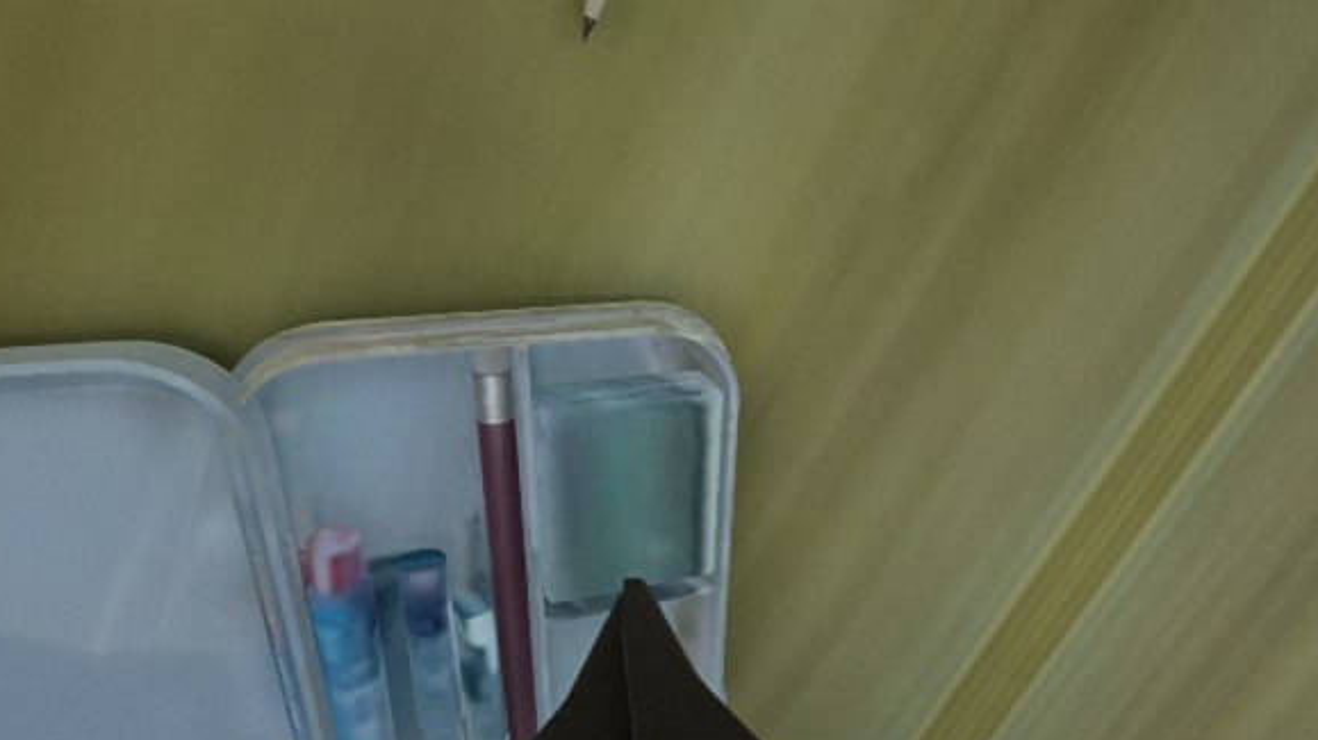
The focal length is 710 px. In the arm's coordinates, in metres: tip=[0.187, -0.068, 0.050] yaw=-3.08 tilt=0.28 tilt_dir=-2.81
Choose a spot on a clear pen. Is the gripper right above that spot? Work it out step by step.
Clear pen: at (479, 722)
Spot straight below the gripper: (588, 516)
Offset right in the image: about -0.025 m
Offset up in the image: about -0.053 m
Image right, in the arm's axes = (cos(yaw), sin(yaw)) = (cos(-3.08), sin(-3.08)) = (-0.998, -0.062)
Image up, in the arm's axes = (-sin(yaw), cos(yaw)) = (0.062, -0.998)
Move = offset right * image right + offset up * image up = -0.025 * (-0.998, -0.062) + (-0.053) * (0.062, -0.998) = (0.022, 0.054) m
New position = tip + move = (0.187, -0.068) + (0.022, 0.054) = (0.209, -0.014) m
Length of the move = sqrt(0.022^2 + 0.054^2) = 0.058 m
Lined up (within 0.02 m)? 0.058 >= 0.02, so no
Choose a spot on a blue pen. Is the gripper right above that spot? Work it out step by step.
Blue pen: at (351, 666)
Spot straight below the gripper: (588, 516)
Offset right in the image: about -0.048 m
Offset up in the image: about -0.027 m
Image right, in the arm's axes = (cos(yaw), sin(yaw)) = (cos(-3.08), sin(-3.08)) = (-0.998, -0.062)
Image up, in the arm's axes = (-sin(yaw), cos(yaw)) = (0.062, -0.998)
Move = offset right * image right + offset up * image up = -0.048 * (-0.998, -0.062) + (-0.027) * (0.062, -0.998) = (0.046, 0.030) m
New position = tip + move = (0.187, -0.068) + (0.046, 0.030) = (0.233, -0.038) m
Length of the move = sqrt(0.046^2 + 0.030^2) = 0.055 m
Lined up (within 0.02 m)? 0.055 >= 0.02, so no
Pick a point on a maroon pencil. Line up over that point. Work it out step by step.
Maroon pencil: at (506, 479)
Spot straight below the gripper: (588, 516)
Offset right in the image: about -0.015 m
Offset up in the image: about 0.007 m
Image right, in the arm's axes = (cos(yaw), sin(yaw)) = (cos(-3.08), sin(-3.08)) = (-0.998, -0.062)
Image up, in the arm's axes = (-sin(yaw), cos(yaw)) = (0.062, -0.998)
Move = offset right * image right + offset up * image up = -0.015 * (-0.998, -0.062) + 0.007 * (0.062, -0.998) = (0.015, -0.006) m
New position = tip + move = (0.187, -0.068) + (0.015, -0.006) = (0.202, -0.074) m
Length of the move = sqrt(0.015^2 + (-0.006)^2) = 0.016 m
Lined up to begin with (within 0.02 m)? 0.016 < 0.02, so yes
